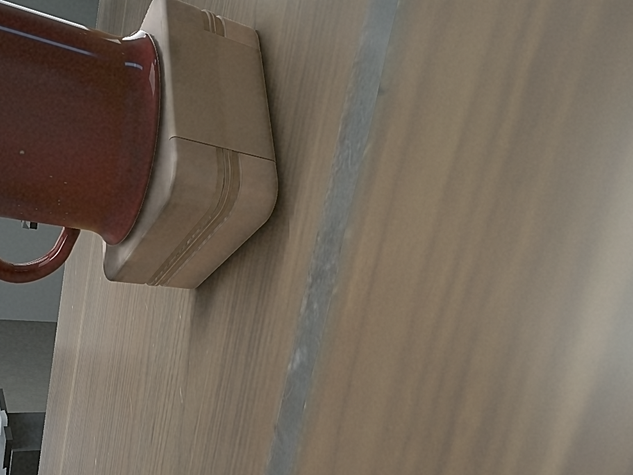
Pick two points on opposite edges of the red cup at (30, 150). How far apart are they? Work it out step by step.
Physical size ≈ 11.5 cm
Opposite edges: (21, 283), (40, 12)
Size in the image = sqrt((40 - 21)^2 + (283 - 12)^2) = 272 px
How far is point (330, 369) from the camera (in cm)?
19.4
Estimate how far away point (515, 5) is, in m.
0.139
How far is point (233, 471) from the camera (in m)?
0.249
